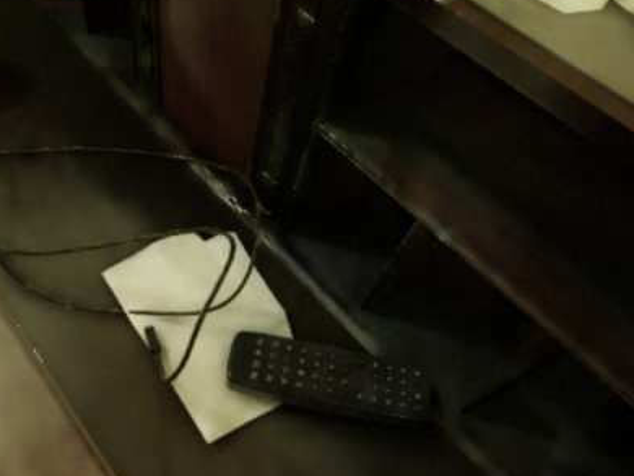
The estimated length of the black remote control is 161mm.
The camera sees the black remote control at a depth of 353mm.
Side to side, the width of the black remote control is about 50mm.
